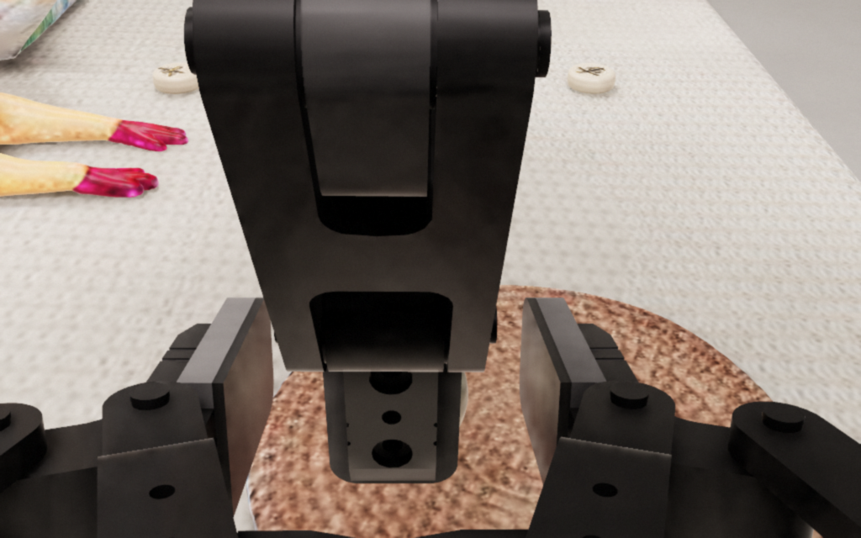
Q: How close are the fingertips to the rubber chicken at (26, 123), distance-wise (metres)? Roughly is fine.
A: 0.32 m
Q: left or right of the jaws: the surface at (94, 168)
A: Left
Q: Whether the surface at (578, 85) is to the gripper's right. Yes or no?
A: Yes
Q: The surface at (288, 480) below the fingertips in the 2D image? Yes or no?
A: Yes
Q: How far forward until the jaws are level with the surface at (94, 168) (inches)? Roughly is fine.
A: 9 in
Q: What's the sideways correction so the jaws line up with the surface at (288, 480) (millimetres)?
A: 31 mm left
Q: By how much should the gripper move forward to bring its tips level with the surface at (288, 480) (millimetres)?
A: 62 mm
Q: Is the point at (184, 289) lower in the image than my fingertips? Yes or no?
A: No
